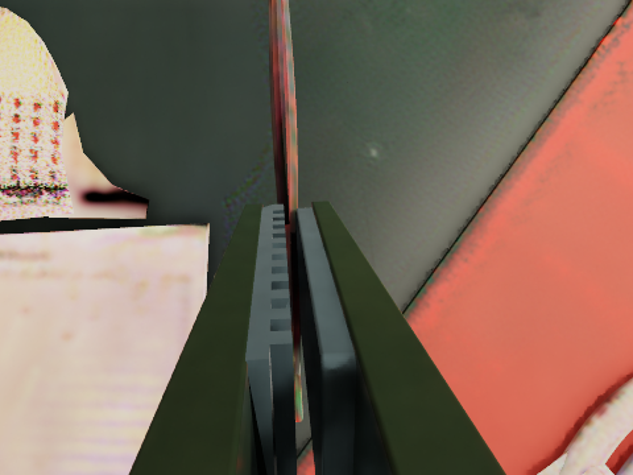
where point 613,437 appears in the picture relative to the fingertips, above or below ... below
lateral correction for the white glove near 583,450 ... right
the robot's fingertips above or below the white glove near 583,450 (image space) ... above
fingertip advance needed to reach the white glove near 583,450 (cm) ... 5.9
